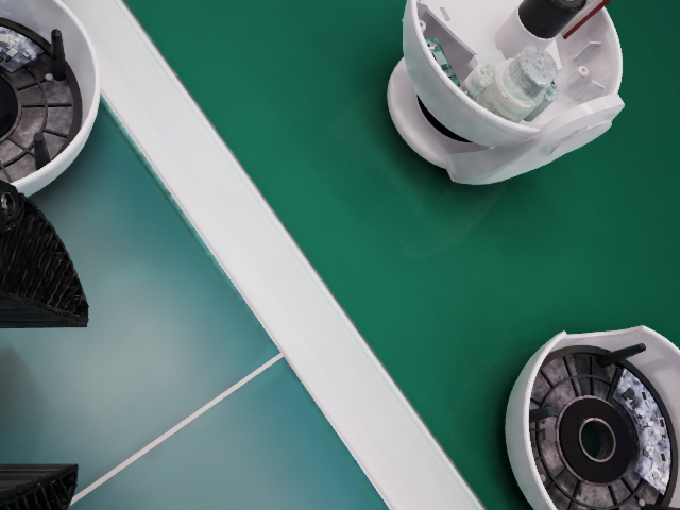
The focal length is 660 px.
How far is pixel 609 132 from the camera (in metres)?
0.436

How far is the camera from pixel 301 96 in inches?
14.82

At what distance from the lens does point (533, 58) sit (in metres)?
0.297

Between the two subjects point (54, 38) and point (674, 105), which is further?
point (674, 105)

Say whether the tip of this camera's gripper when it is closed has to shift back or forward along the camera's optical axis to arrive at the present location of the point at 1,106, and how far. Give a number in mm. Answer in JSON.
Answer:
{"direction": "forward", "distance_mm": 127}

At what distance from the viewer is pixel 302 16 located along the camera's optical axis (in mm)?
395

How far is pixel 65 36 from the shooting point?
318mm

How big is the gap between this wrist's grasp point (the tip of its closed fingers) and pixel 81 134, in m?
0.143

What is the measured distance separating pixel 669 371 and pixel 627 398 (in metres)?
0.028

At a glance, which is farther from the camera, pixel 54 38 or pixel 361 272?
pixel 361 272

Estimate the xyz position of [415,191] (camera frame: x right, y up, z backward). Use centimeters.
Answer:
(4.4, 3.6, -37.8)

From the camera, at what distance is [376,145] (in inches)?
14.99

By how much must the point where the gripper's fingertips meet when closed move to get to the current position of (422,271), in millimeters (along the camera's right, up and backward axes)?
(128, 29, -182)

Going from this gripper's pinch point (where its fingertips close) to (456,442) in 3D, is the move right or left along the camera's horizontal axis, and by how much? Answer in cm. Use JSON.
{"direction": "right", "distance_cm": 14.2}

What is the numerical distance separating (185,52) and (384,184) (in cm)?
13.2

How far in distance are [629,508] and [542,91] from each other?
0.219m

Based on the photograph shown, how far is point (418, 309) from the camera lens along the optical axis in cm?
35.4

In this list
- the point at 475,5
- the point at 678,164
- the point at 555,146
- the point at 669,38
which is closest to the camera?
the point at 555,146

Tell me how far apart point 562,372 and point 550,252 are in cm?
7.4

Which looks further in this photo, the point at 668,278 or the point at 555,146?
the point at 668,278

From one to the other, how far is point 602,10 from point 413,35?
0.385 ft

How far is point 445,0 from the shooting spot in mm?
337

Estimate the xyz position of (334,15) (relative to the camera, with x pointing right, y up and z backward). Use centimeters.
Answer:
(-0.4, 14.7, -40.2)

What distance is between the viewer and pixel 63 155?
281mm

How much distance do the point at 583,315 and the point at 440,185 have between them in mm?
113

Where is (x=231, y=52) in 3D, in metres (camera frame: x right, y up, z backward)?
(-0.062, 0.115, -0.372)

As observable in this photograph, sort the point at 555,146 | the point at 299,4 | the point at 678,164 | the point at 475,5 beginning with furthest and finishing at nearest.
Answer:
1. the point at 678,164
2. the point at 299,4
3. the point at 475,5
4. the point at 555,146
